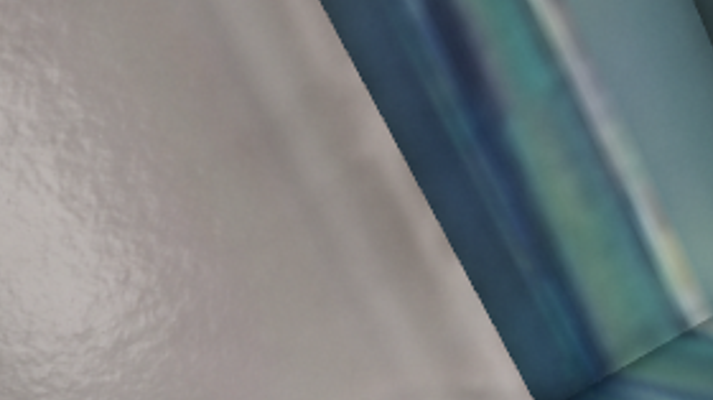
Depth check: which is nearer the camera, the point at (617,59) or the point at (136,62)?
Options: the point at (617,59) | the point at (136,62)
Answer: the point at (136,62)
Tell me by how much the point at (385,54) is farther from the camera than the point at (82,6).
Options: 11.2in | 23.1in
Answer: 11.2in
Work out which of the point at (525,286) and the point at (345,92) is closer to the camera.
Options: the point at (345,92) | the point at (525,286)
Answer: the point at (345,92)
